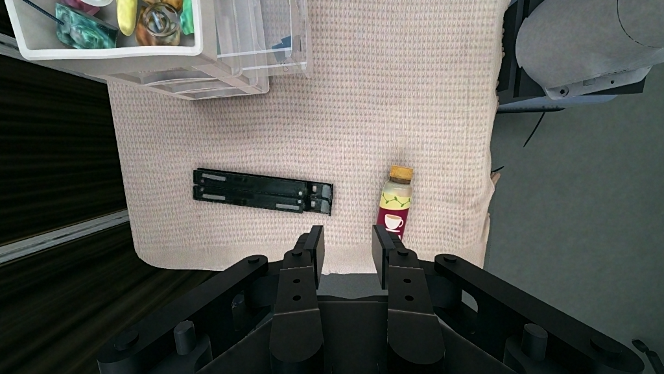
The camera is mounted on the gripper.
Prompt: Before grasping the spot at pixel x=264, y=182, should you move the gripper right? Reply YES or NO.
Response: NO

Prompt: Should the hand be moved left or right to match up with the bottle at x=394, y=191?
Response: Right

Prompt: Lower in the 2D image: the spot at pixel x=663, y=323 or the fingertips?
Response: The spot at pixel x=663, y=323

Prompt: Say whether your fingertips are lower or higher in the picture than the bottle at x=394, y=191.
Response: Lower

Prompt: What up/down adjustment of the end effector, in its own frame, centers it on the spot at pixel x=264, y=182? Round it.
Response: 2 centimetres down

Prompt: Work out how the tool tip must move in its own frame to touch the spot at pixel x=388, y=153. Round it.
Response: 8 centimetres to the right / 4 centimetres up / 33 centimetres forward

